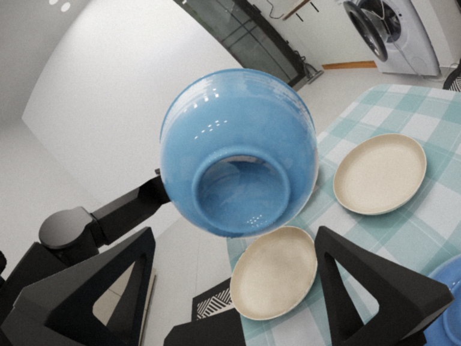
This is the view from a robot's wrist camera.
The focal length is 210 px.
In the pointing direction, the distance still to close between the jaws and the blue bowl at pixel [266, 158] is 3.8 cm.
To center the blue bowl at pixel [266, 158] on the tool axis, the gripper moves 2.0 cm to the right and 3.0 cm up.
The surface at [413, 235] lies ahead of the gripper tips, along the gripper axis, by 7.4 cm.
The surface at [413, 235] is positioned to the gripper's right.
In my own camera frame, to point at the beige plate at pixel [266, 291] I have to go down.
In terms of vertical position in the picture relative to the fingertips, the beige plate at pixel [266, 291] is further down.
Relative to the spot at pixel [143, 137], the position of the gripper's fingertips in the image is lower.
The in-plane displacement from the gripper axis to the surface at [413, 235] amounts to 27.1 cm to the right and 10.3 cm down.
